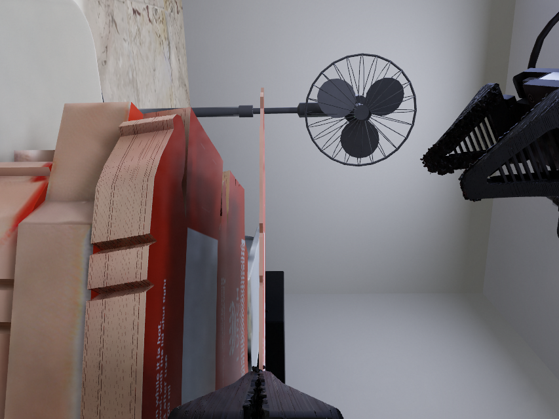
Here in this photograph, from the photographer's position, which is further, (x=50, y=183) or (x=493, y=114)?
(x=493, y=114)

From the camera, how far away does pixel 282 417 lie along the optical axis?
0.408 ft

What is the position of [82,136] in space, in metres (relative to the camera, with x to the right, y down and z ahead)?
(-0.113, -0.042, 0.273)

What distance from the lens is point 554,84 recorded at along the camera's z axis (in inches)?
12.11

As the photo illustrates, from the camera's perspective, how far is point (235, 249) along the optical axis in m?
0.528

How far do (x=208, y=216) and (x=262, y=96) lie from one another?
0.498ft

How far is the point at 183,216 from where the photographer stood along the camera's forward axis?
282mm

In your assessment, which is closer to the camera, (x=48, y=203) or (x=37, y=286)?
(x=37, y=286)

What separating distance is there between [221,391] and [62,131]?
19.3 centimetres

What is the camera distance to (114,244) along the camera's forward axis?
229 millimetres

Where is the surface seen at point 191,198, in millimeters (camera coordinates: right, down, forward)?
(-55, -7, 303)

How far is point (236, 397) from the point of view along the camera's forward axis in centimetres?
14.3

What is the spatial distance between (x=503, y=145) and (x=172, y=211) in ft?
0.668

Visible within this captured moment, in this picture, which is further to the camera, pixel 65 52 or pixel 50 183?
pixel 65 52

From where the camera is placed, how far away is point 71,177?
0.861 ft

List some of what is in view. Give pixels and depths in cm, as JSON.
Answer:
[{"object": "flattened box", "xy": [261, 259], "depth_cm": 19.4}]

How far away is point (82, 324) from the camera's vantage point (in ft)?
0.726

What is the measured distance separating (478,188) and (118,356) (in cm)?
23.5
